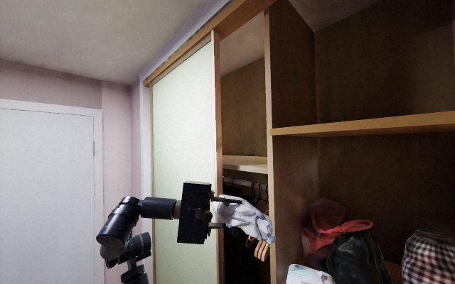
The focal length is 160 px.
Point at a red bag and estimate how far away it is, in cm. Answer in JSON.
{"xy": [317, 228], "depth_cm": 60.3}
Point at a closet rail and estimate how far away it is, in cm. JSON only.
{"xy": [249, 183], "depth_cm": 94.0}
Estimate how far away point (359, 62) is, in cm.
76.8
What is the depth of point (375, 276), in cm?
51.5
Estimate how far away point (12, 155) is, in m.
1.110
